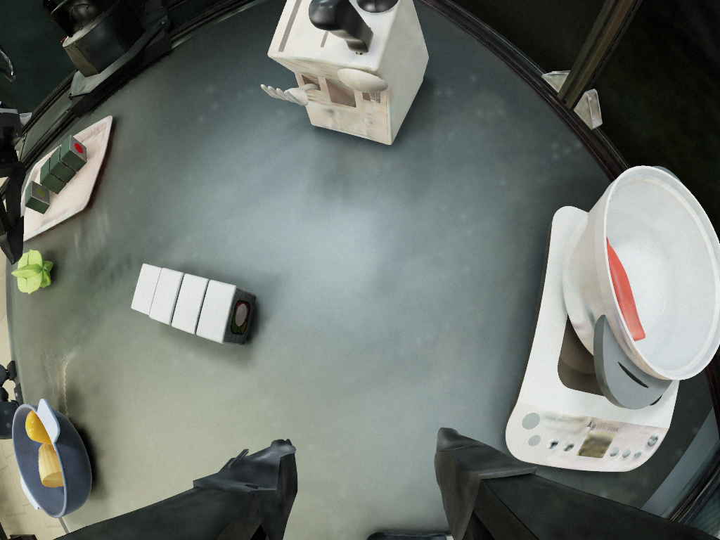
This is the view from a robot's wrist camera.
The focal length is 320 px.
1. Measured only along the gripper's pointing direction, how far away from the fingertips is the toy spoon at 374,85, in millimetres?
108 mm
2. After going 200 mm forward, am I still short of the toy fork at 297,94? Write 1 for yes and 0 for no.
0
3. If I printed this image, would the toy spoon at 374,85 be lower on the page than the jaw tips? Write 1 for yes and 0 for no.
0
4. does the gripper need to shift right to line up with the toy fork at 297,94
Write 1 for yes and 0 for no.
0
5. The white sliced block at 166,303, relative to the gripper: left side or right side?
left
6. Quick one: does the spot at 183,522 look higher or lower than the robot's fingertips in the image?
lower
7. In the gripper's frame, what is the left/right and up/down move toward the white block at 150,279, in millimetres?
156 mm to the left, 18 mm up
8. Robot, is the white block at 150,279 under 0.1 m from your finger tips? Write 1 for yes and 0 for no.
0
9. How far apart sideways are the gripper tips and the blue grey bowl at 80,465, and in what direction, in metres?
0.26 m to the left
